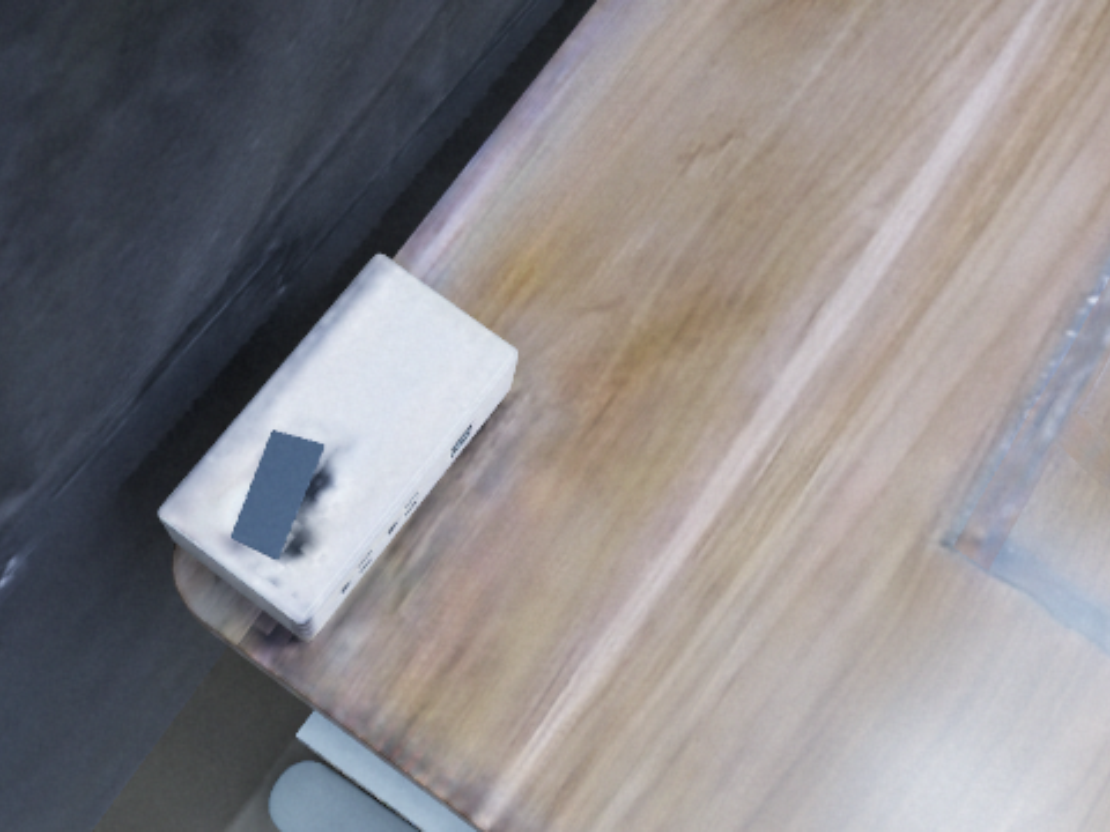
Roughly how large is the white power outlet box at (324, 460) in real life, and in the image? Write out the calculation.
Real span: about 14.0 cm
Edge pixels: (229, 583), (449, 303)
Span in the image = sqrt((449 - 229)^2 + (583 - 303)^2) = 356 px
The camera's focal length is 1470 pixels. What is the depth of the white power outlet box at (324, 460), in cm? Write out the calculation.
Depth = focal length * real span / span in the image = 1470 * 14.0 / 356 = 57.8 cm
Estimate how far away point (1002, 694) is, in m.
0.607
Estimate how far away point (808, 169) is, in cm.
67.1
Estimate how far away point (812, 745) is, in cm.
59.5
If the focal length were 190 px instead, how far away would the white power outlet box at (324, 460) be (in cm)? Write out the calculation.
Depth = focal length * real span / span in the image = 190 * 14.0 / 356 = 7.5 cm
